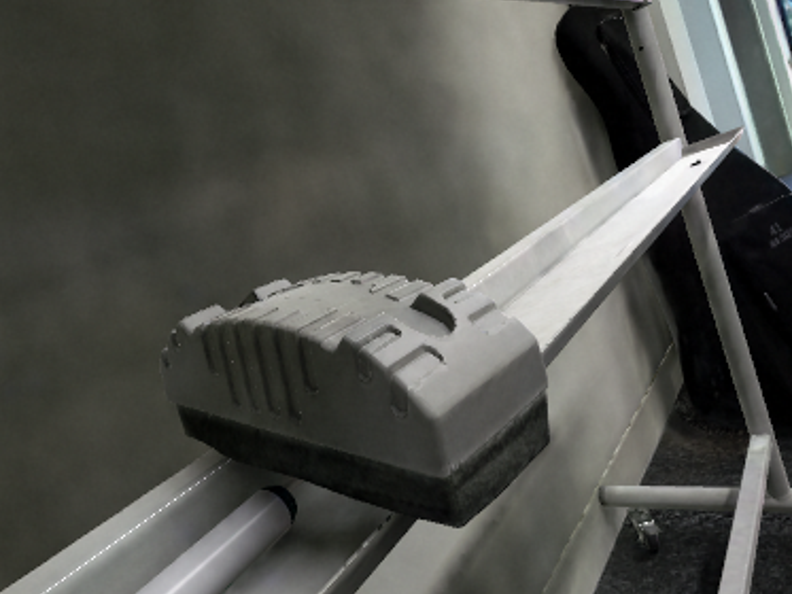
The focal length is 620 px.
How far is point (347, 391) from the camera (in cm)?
16.6
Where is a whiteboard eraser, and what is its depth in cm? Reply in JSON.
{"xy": [362, 410], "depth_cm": 16.4}
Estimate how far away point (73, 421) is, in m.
0.49
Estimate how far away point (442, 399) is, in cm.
15.2
